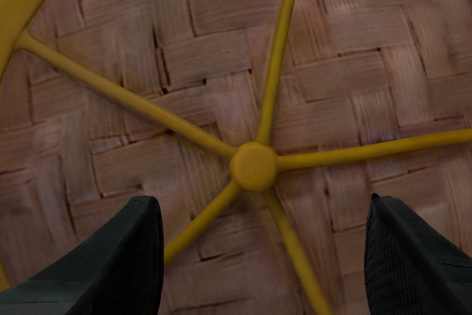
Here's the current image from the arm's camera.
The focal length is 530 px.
How far apart are the fingertips and point <447, 150>?
(A) 0.249 meters
(B) 0.085 meters
(C) 0.145 meters
-> (B)
How far is point <257, 240> in front of your fingers, counting only the direction they point?
(A) 0.038 meters
(B) 0.017 meters
(C) 0.083 meters
-> (A)
To aim at point <257, 240>, where should the TCP go, across and up or down?
(A) left: 0.001 meters / down: 0.029 meters
(B) left: 0.001 meters / up: 0.029 meters
-> (A)
